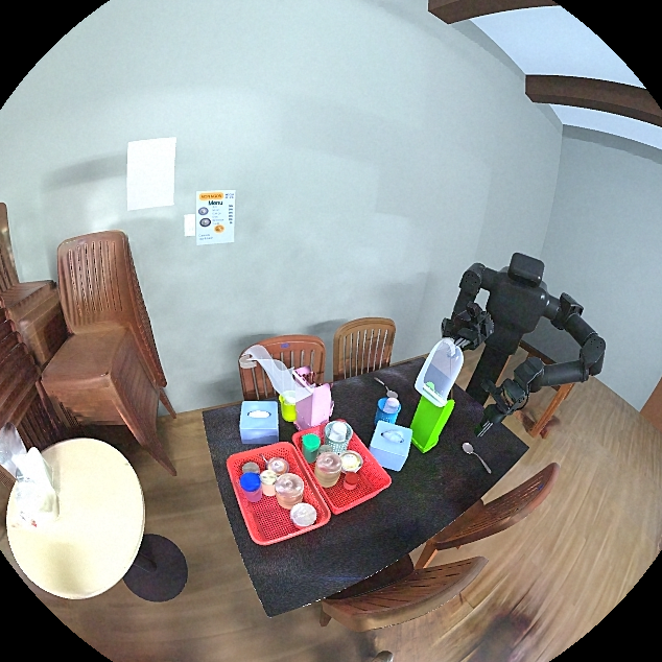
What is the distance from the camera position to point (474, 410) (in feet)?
3.766

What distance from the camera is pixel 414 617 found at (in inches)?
12.04

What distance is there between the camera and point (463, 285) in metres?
1.109

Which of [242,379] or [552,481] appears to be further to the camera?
[242,379]

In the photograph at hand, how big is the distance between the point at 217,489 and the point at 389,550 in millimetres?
1148

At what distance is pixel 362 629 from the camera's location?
0.981 ft

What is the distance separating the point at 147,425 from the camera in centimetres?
108.5

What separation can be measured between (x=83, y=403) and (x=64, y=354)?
23.6 cm

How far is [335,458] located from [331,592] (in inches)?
16.02

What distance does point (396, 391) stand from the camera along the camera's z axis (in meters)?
1.242

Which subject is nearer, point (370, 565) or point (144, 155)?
point (370, 565)

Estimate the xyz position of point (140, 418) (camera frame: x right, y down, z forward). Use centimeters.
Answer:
(-88.3, 40.5, 101.1)

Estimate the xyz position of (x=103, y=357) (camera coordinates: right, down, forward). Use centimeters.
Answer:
(-91.5, 10.8, 83.4)

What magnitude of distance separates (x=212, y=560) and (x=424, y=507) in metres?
1.090

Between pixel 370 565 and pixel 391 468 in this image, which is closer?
pixel 370 565

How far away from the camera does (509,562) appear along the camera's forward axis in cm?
94.5

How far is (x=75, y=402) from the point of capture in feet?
2.526

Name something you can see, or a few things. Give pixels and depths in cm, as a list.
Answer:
- green caddy (426, 430): 90.0 cm
- blue tissue box (263, 411): 92.2 cm
- pink caddy (314, 410): 85.7 cm
